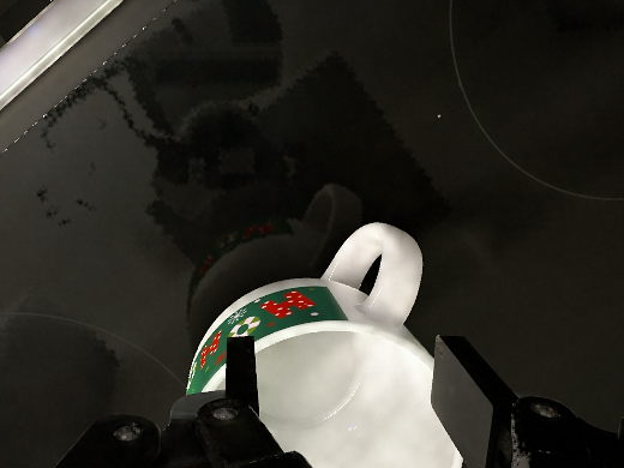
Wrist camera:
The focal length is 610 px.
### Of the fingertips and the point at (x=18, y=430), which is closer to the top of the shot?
the fingertips

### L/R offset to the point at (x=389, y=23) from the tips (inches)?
right by 1.8 inches

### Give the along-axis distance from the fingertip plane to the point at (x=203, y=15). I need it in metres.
approx. 0.154 metres

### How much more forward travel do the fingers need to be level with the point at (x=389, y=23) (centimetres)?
approx. 15.9 centimetres

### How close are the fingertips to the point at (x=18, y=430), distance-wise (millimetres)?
approx. 242 millimetres

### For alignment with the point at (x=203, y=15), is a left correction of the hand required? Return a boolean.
true

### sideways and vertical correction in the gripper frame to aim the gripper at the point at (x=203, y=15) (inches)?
left by 1.7 inches, then up by 4.2 inches

